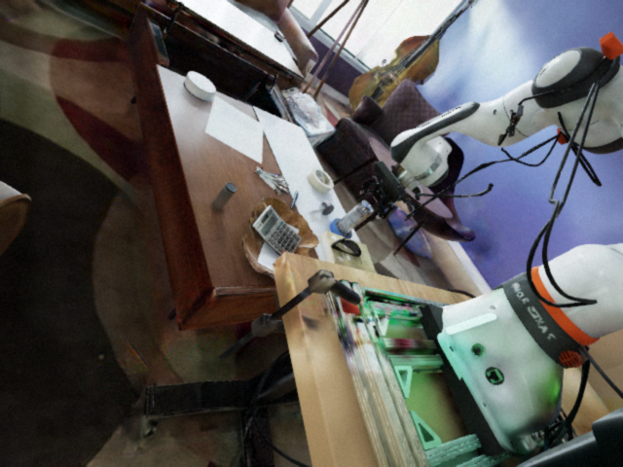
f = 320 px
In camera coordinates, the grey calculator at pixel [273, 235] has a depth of 88.8 cm.
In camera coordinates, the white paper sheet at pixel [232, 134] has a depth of 114.0 cm.
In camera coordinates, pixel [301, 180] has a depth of 126.7 cm.
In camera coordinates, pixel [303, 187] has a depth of 124.4 cm.
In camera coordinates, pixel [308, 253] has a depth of 93.0 cm.
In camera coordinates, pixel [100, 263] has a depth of 99.2 cm.
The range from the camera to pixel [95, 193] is 112.3 cm.
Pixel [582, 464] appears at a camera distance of 28.7 cm.
